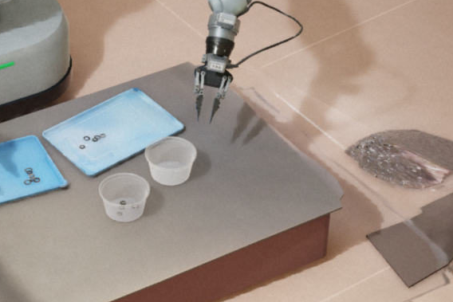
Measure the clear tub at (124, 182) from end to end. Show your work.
Real size ≈ 12.0 cm
Edge pixels: (118, 172), (134, 219)
Apparent size = sqrt((134 - 118)^2 + (219 - 172)^2) = 50 px
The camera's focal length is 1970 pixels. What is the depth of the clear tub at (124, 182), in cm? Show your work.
Distance from the camera = focal length * real size / apparent size = 1970 * 12.0 / 50 = 472.8 cm
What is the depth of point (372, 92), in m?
5.188
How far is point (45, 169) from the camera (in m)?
4.669
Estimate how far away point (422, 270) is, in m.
4.650
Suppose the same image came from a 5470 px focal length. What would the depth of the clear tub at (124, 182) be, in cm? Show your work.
Distance from the camera = focal length * real size / apparent size = 5470 * 12.0 / 50 = 1312.8 cm
